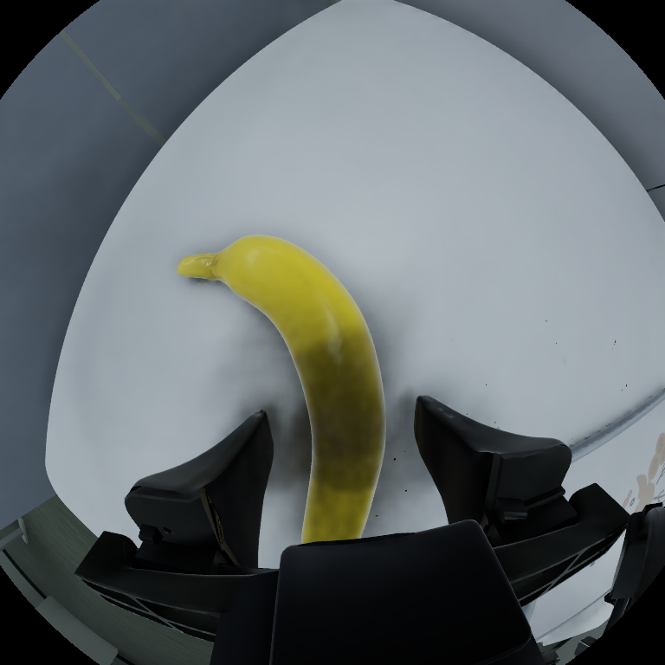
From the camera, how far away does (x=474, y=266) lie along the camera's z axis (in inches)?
5.31

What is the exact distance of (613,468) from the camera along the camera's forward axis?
0.399ft

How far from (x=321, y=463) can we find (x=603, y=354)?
0.687 ft

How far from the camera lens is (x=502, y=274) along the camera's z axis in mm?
135

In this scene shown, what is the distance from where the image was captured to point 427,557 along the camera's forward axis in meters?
0.023

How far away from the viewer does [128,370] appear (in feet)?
0.452

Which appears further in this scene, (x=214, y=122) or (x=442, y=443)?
(x=214, y=122)

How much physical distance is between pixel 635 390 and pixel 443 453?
0.235m

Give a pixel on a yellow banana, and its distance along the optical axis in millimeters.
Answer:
[305, 283], 102 millimeters

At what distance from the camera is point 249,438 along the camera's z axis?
0.304 feet

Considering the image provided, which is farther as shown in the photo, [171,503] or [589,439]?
[589,439]

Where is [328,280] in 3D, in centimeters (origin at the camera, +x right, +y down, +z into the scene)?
(-0.1, -2.0, 10.6)

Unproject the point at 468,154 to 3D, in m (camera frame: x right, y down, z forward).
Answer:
(0.082, -0.108, 0.132)

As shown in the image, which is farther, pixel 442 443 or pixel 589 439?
pixel 589 439

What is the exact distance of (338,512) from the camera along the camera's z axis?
0.105m

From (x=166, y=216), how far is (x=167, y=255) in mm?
24

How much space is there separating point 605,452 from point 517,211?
0.624 feet

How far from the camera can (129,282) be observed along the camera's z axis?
0.136 m
